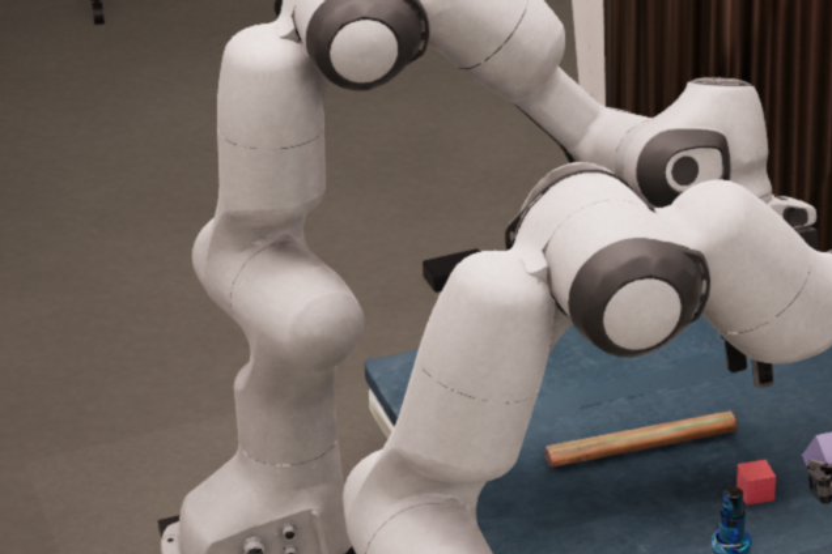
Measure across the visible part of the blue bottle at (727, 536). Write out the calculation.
Real span ≈ 4.1 cm
Edge pixels: (711, 536), (752, 538)
Span in pixels = √((752 − 711)² + (538 − 536)²) = 41 px
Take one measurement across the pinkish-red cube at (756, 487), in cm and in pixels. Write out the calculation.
Real span ≈ 4.9 cm
Edge pixels: (753, 461), (759, 503)
Span in pixels = √((759 − 753)² + (503 − 461)²) = 42 px
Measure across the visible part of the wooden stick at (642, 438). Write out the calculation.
Real span ≈ 24.2 cm
Edge pixels: (545, 457), (736, 420)
Span in pixels = √((736 − 545)² + (457 − 420)²) = 195 px
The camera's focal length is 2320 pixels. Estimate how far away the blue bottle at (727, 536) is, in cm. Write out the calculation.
Distance from the camera = focal length × real span / span in pixels = 2320 × 4.1 / 41 = 232.0 cm
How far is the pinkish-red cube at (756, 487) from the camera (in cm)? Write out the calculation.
Distance from the camera = focal length × real span / span in pixels = 2320 × 4.9 / 42 = 270.7 cm
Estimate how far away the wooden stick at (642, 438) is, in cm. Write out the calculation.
Distance from the camera = focal length × real span / span in pixels = 2320 × 24.2 / 195 = 287.9 cm
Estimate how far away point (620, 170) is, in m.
2.501
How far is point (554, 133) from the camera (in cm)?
254.5
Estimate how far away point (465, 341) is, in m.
1.949
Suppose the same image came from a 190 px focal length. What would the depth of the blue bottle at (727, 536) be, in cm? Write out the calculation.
Distance from the camera = focal length × real span / span in pixels = 190 × 4.1 / 41 = 19.0 cm
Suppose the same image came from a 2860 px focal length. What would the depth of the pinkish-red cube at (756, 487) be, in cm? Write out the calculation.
Distance from the camera = focal length × real span / span in pixels = 2860 × 4.9 / 42 = 333.7 cm
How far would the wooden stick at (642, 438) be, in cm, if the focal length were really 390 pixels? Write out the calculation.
Distance from the camera = focal length × real span / span in pixels = 390 × 24.2 / 195 = 48.4 cm
